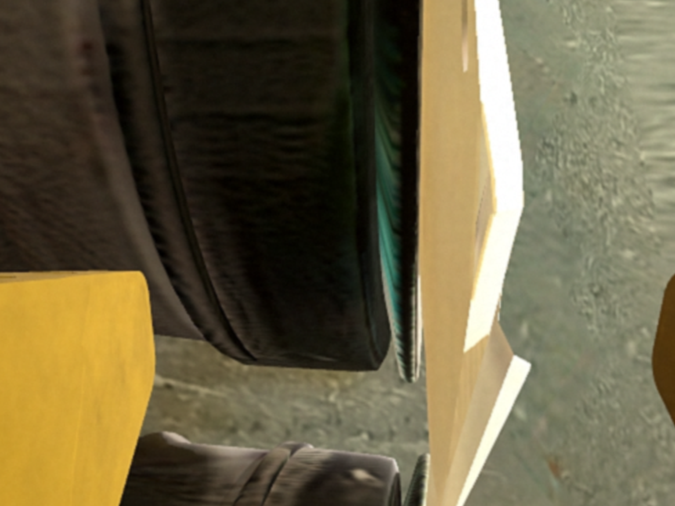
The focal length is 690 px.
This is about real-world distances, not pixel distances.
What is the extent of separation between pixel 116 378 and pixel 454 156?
7.0 cm

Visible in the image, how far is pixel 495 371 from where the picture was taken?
0.435 ft

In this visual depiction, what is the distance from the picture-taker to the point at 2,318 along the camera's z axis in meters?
0.05

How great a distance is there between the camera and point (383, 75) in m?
0.17

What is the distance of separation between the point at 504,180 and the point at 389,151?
6.4 centimetres

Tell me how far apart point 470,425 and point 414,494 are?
0.20 meters

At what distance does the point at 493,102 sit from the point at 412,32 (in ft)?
0.16

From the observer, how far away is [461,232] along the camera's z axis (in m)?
0.12

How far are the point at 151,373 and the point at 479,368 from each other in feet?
0.24

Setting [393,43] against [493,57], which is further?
[393,43]

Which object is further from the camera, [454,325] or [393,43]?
[393,43]

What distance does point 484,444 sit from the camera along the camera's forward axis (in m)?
0.14

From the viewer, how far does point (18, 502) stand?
51 mm

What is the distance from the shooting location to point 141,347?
0.262 ft

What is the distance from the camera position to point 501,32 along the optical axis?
0.364ft

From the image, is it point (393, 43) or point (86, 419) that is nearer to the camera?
point (86, 419)

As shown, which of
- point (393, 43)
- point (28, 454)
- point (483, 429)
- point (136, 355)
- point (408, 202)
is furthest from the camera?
point (408, 202)

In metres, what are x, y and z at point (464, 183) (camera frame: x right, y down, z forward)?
(0.022, -0.012, 0.118)

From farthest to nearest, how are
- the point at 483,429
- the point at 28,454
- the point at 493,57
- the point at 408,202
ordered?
the point at 408,202
the point at 483,429
the point at 493,57
the point at 28,454

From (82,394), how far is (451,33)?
8.2 cm

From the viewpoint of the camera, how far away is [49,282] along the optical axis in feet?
0.18

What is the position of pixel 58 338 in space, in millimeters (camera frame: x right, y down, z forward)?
(-23, 7, 57)

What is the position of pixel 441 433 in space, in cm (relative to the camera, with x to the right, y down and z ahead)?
(2.1, 3.7, 14.1)
